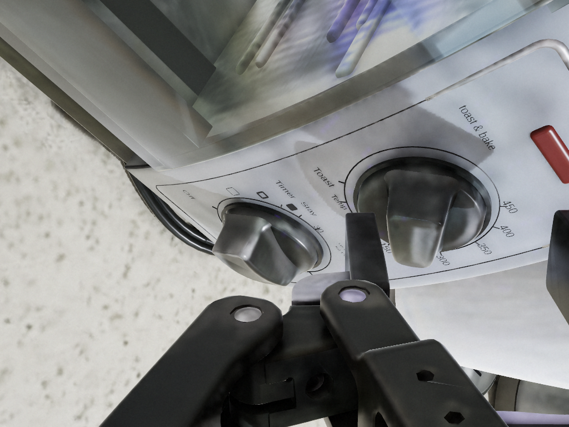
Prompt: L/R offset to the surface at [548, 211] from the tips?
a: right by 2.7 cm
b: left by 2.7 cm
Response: a

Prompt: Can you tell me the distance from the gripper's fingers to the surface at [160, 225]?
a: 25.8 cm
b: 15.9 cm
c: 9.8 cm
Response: b

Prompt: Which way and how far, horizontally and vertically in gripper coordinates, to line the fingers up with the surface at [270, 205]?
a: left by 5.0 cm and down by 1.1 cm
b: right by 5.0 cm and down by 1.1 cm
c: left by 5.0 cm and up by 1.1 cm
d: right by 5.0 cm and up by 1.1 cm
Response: a

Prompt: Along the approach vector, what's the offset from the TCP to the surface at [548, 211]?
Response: 2.0 cm

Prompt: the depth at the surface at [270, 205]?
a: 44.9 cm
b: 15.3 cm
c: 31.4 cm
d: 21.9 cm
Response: d

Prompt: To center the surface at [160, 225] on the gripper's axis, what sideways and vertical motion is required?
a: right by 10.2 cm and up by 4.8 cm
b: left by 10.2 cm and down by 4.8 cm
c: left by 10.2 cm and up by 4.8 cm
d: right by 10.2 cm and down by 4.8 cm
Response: b

